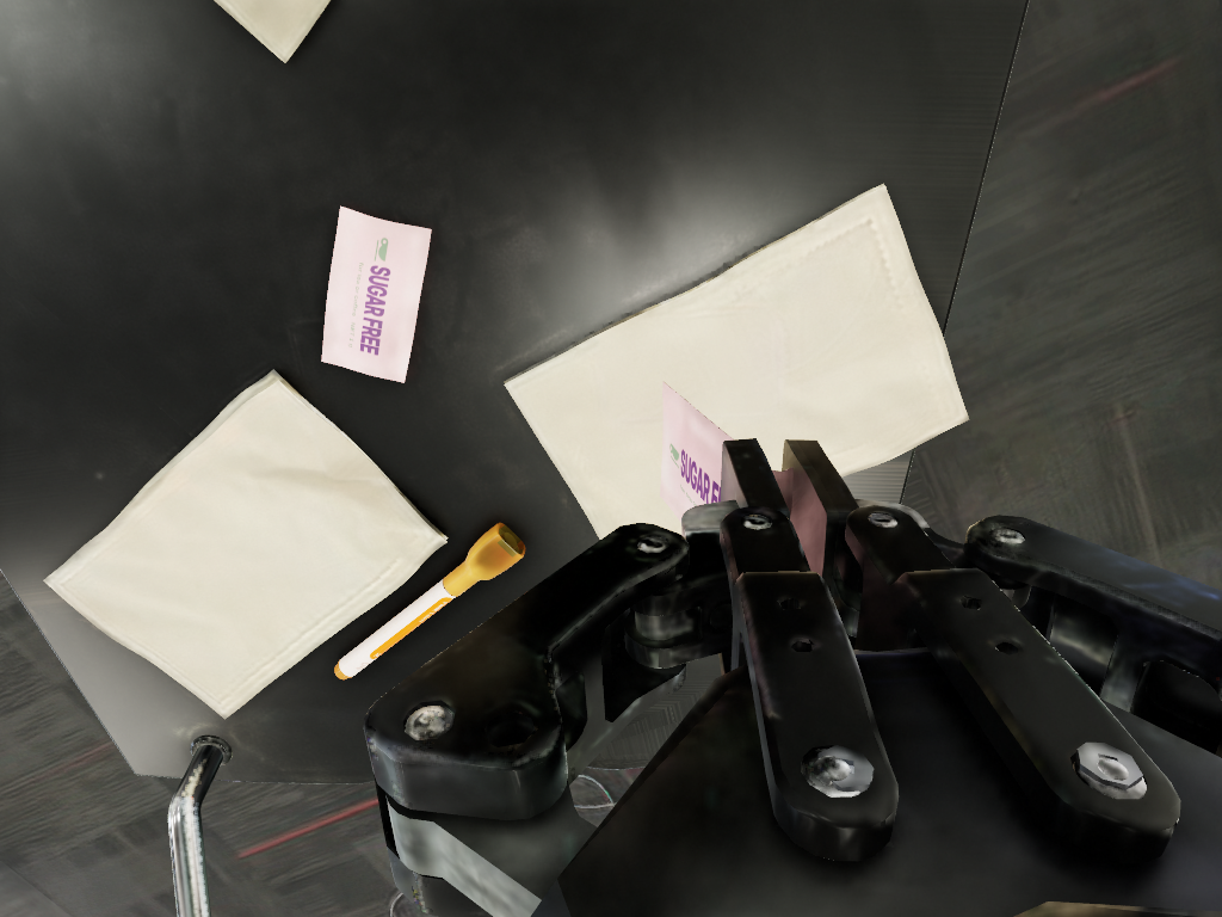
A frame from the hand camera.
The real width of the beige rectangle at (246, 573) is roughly 4.2 in.
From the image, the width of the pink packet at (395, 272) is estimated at 1.4 in.
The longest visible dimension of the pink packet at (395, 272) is 2.4 in.
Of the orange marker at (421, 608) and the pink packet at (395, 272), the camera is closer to the pink packet.
